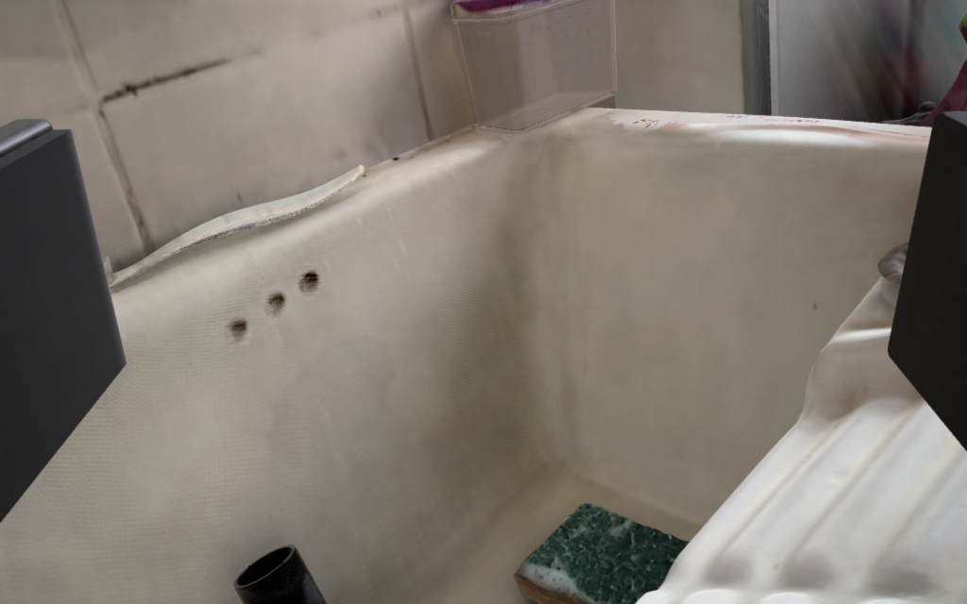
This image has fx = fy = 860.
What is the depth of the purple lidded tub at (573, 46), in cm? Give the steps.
Actual span: about 7.8 cm
Edges: (532, 5), (551, 122)
Span in pixels = sqrt((551 - 532)^2 + (122 - 5)^2) = 119 px
Depth = focal length * actual span / span in pixels = 860 * 7.8 / 119 = 56.4 cm
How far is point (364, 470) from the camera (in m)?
0.542
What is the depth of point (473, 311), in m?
0.586
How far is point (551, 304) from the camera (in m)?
0.629
